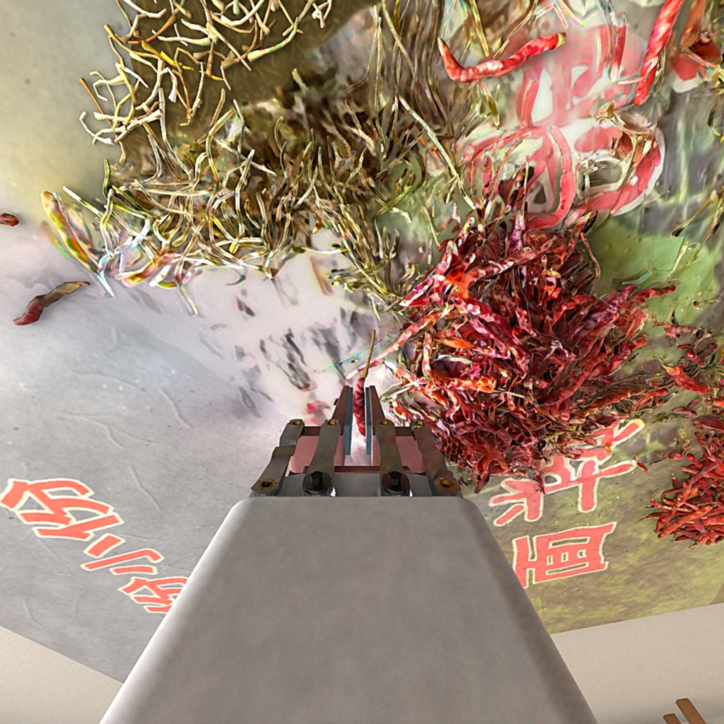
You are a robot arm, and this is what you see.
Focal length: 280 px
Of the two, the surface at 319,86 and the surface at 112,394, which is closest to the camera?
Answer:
surface at 319,86
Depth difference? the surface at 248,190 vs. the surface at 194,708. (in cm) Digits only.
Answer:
17.9
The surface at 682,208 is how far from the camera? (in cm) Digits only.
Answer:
25.4
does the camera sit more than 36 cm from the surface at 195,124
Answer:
no
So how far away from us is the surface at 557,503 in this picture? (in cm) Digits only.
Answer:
44.0
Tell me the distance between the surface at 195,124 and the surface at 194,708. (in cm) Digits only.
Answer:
29.4
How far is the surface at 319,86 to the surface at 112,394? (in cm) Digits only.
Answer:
36.0
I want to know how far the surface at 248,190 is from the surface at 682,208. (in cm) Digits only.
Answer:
38.5
